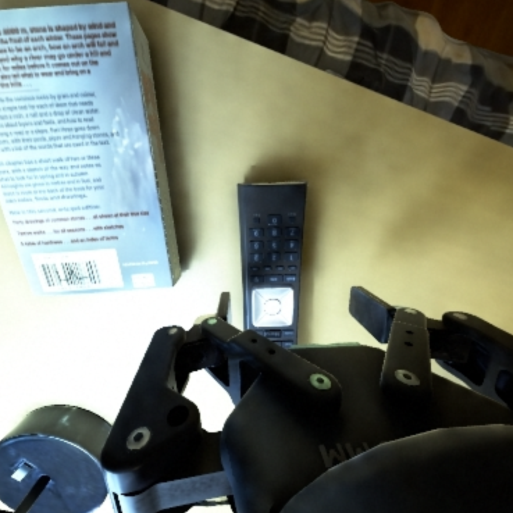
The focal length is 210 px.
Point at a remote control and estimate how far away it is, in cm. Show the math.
Position in the image: (264, 312)
Endpoints: (240, 264), (301, 264)
Span in the image = 301 - 240 = 61 px
Real span ≈ 4.7 cm
Depth = focal length × real span / span in the image = 210 × 4.7 / 61 = 16.2 cm
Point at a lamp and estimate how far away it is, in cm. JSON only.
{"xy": [25, 480], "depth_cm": 20.8}
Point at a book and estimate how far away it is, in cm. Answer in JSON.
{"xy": [70, 157], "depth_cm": 13.6}
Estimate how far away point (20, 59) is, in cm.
12.2
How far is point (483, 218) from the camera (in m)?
0.179
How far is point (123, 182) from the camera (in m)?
0.141
